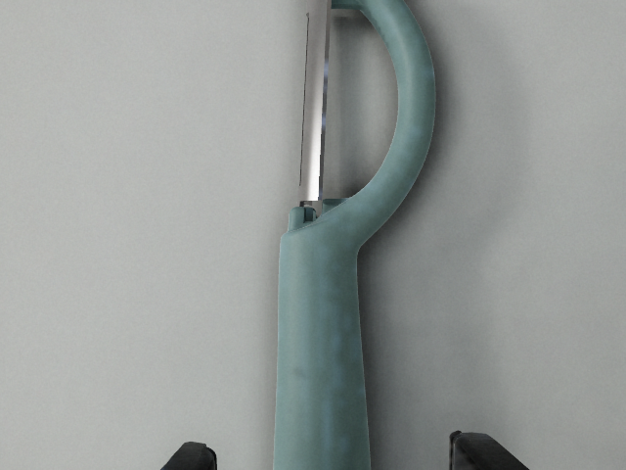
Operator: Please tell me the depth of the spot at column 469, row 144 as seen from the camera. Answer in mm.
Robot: 165
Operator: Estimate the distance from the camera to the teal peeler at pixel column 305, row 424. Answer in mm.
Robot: 146
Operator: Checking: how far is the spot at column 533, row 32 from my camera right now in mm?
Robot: 165
